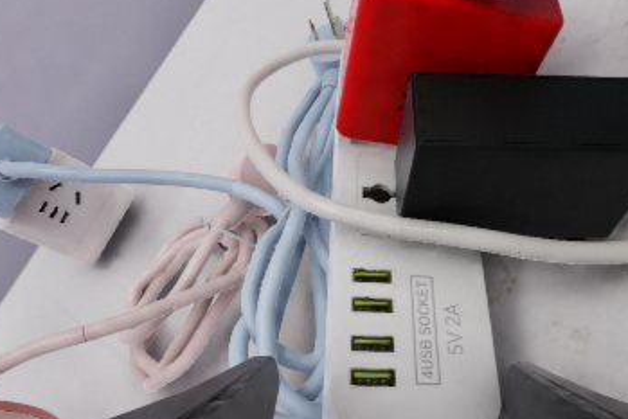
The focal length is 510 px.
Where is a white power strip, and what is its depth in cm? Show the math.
Position in the image: (420, 292)
Edge pixels: (326, 337), (492, 344)
Span in the image = sqrt((492 - 326)**2 + (344 - 337)**2) = 166 px
Physical span ~ 5.0 cm
Depth = focal length * physical span / span in the image = 510 * 5.0 / 166 = 15.4 cm
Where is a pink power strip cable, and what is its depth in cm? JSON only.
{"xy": [206, 292], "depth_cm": 22.1}
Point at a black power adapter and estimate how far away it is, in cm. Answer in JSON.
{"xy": [506, 166], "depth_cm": 14.1}
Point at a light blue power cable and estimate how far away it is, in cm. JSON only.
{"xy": [143, 177], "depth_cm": 23.0}
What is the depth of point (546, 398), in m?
0.11
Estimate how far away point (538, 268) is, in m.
0.18
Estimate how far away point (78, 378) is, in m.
0.30
